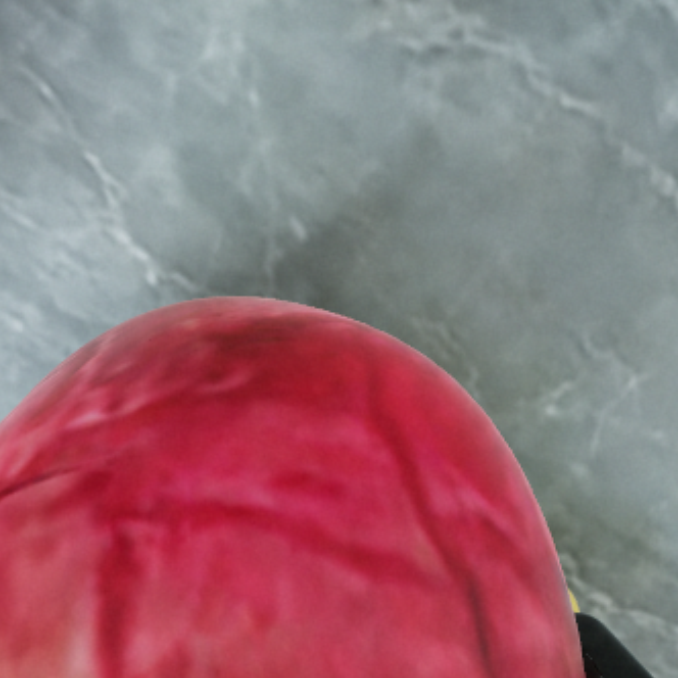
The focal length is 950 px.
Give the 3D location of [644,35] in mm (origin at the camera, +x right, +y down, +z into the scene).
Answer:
(46, -46, 144)

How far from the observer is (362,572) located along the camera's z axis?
0.074m

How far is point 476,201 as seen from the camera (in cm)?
15.1

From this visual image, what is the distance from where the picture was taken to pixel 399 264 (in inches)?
6.04

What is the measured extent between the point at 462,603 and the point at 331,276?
0.270ft

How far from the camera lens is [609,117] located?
5.87 inches

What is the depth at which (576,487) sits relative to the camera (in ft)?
0.583

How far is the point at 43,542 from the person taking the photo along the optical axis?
73 mm

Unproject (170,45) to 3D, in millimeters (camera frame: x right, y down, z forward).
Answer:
(-24, -43, 132)

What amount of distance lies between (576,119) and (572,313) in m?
0.033

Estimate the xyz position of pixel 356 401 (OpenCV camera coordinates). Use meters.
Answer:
(0.001, 0.005, 0.088)

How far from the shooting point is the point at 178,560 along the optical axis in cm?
7.1

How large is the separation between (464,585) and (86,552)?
29mm

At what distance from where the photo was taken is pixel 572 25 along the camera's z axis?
0.465ft

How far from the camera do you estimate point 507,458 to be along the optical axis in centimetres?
9.7
